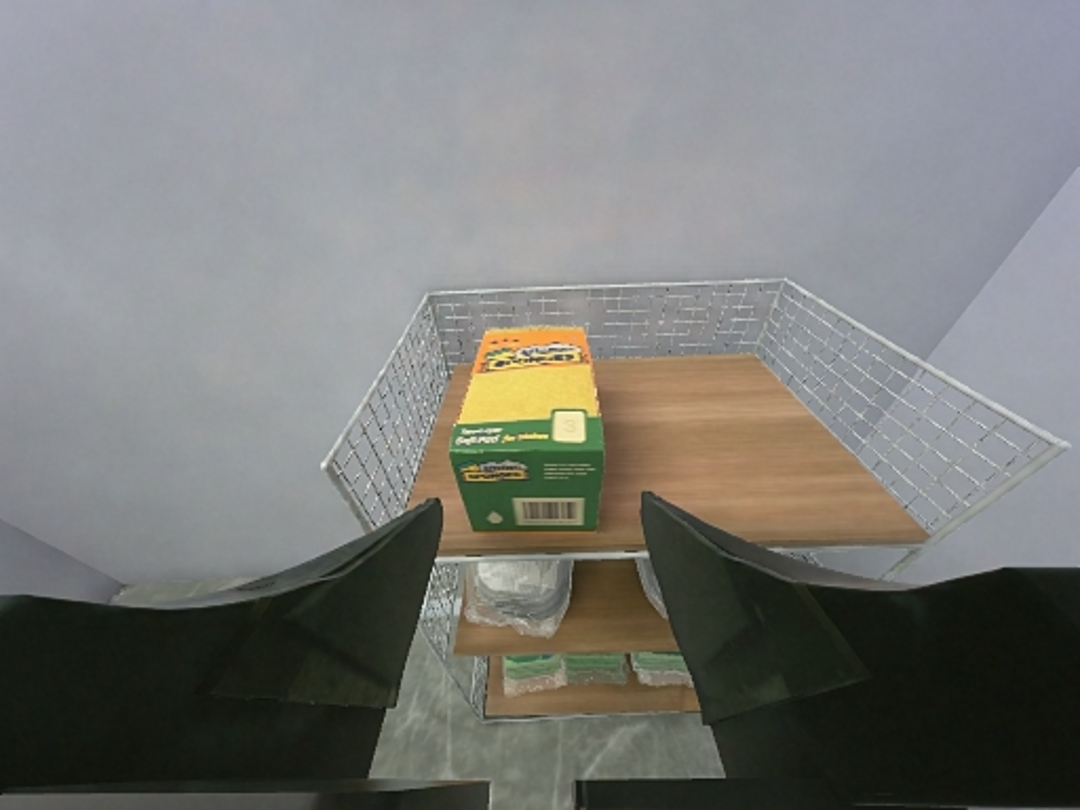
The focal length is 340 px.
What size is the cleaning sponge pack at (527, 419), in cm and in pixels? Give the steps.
Actual span ~ 13.2 cm
Edges: (527, 327), (527, 533)
Apparent span = 533 - 327 = 206 px
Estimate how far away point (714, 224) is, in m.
0.279
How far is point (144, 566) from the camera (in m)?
0.568
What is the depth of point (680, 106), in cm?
23.1
